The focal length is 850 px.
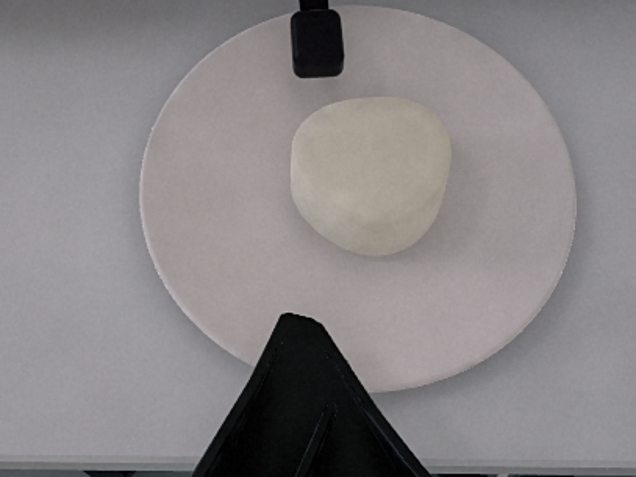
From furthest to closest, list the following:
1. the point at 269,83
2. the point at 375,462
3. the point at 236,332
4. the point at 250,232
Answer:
the point at 269,83 → the point at 250,232 → the point at 236,332 → the point at 375,462

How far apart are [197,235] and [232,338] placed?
1.69 inches

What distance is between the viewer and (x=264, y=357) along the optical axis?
0.783 feet

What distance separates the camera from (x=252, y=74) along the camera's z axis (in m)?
0.332

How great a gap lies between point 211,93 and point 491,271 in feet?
0.409

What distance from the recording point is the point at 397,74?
336 mm

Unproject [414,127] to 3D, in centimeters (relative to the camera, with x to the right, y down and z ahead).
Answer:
(3.3, -3.8, 29.5)

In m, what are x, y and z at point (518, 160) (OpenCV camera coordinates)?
(0.074, -0.029, 0.319)

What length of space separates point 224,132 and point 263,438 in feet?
0.458

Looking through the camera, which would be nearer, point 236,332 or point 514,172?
point 236,332

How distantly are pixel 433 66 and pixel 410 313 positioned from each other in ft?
0.337

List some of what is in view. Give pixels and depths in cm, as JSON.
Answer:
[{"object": "pale cream rounded block", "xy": [343, 160], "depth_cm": 28.9}]

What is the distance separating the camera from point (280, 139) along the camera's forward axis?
0.326 m

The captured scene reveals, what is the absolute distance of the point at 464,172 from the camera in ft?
1.056

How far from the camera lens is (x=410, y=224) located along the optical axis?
28.8 cm

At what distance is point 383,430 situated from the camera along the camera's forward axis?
219 mm

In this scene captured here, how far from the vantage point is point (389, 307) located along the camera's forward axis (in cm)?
29.7

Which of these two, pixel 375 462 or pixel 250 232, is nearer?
pixel 375 462
